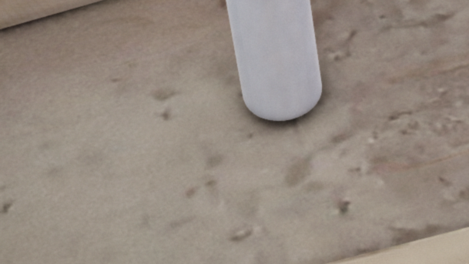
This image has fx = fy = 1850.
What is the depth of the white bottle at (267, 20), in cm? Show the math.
Real span: about 5.4 cm
Edges: (230, 26), (311, 14)
Span in pixels = sqrt((311 - 230)^2 + (26 - 14)^2) = 82 px
Distance = focal length * real span / span in pixels = 1850 * 5.4 / 82 = 121.8 cm
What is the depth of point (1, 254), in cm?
119.4
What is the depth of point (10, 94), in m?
1.314
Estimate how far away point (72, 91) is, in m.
1.310
